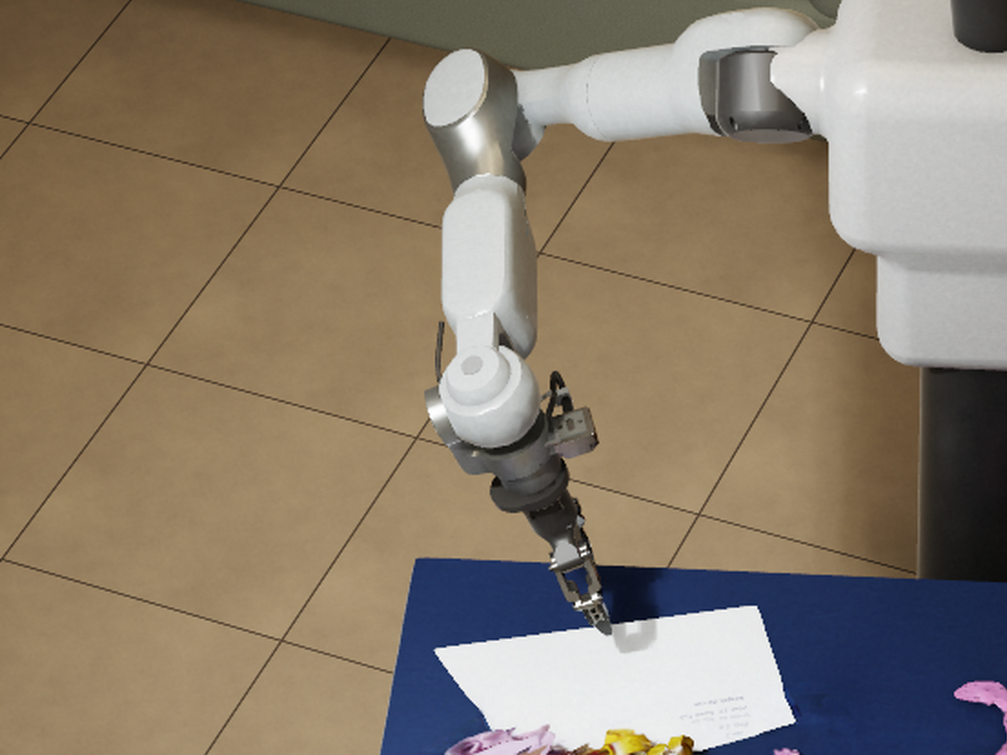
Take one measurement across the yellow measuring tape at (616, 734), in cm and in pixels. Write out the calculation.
Actual size: about 8.7 cm
Edges: (604, 741), (693, 741)
Apparent size = 693 - 604 = 89 px
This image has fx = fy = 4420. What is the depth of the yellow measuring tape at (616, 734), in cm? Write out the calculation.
Depth = focal length * actual size / apparent size = 4420 * 8.7 / 89 = 432.1 cm
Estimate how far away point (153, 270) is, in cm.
607.2
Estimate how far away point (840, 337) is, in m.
5.916
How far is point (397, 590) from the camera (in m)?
5.586
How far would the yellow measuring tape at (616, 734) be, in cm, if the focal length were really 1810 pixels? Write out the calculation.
Depth = focal length * actual size / apparent size = 1810 * 8.7 / 89 = 176.9 cm
